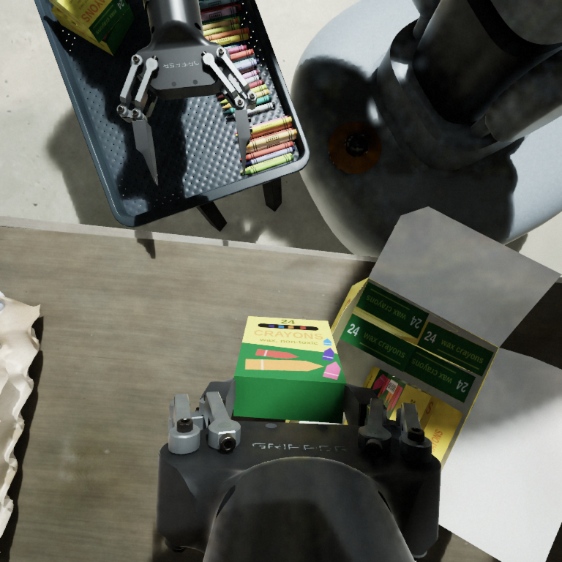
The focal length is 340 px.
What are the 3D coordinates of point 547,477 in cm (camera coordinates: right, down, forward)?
(21.8, 16.1, 27.9)

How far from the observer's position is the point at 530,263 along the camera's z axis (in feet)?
0.973

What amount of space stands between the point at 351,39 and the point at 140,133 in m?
0.506

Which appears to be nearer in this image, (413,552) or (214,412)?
(413,552)

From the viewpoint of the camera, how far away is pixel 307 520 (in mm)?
65

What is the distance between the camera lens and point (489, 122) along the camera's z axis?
0.474 m

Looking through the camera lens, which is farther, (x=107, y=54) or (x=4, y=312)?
(x=107, y=54)

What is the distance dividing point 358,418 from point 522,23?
434 mm

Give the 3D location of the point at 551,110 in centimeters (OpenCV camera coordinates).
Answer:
(32.6, -20.6, 41.2)

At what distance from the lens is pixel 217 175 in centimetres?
53.3

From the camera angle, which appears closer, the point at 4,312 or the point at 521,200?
the point at 4,312

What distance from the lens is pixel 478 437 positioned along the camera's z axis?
31.5cm

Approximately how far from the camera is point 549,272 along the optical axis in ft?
0.965

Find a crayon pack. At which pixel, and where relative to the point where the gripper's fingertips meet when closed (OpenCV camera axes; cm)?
[289,377], offset (0.0, -1.0, -2.1)

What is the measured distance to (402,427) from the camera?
143mm

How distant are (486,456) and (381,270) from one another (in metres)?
0.191

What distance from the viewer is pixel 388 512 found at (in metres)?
0.081

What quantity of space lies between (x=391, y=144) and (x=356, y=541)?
0.647 meters
